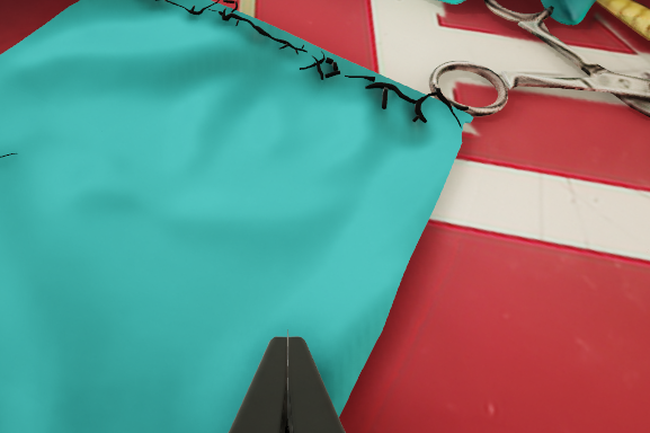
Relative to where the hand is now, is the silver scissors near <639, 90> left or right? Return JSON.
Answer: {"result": "right"}
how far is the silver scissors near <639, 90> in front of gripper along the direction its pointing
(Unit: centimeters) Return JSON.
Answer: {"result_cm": 7.8}
